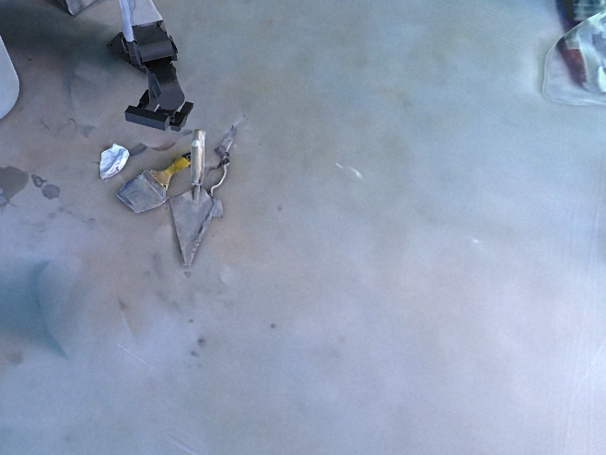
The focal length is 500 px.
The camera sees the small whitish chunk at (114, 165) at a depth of 1.37m.
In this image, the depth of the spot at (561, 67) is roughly 1.72m.
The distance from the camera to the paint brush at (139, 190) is 1.36m.
